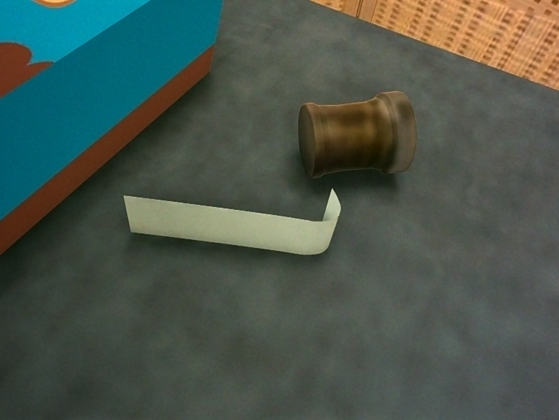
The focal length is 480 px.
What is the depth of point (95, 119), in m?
0.150
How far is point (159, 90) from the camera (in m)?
0.175
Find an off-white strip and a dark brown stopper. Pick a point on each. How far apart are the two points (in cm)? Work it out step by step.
Off-white strip: at (194, 221), depth: about 14.6 cm
Dark brown stopper: at (387, 133), depth: about 15.8 cm
Difference across the image: about 6.8 cm
Depth difference = 15.8 - 14.6 = 1.2 cm
Distance = sqrt(difference across the image^2 + depth difference^2) = sqrt(6.8^2 + 1.2^2) = 6.9 cm
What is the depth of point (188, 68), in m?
0.186
